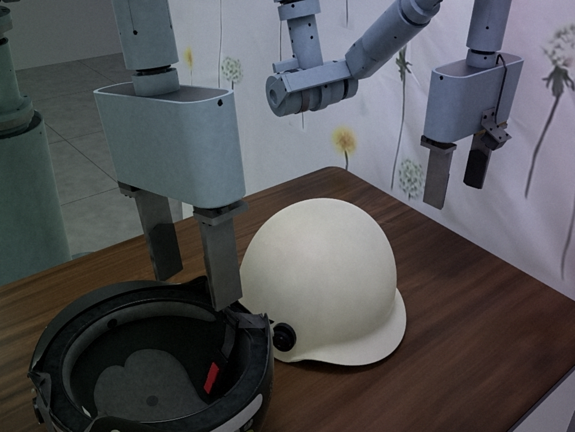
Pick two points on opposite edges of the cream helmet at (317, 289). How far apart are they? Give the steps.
True span ≈ 20.5 cm
Endpoints: (299, 202), (334, 363)
Span in pixels = √((334 - 299)² + (363 - 202)²) = 165 px
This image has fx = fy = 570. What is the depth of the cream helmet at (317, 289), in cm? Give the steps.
Depth = focal length · true span / span in pixels = 570 · 20.5 / 165 = 70.8 cm
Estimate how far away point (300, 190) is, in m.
1.088
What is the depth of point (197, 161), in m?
0.423
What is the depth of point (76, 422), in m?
0.485
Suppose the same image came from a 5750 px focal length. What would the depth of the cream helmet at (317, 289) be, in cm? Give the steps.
Depth = focal length · true span / span in pixels = 5750 · 20.5 / 165 = 714.4 cm
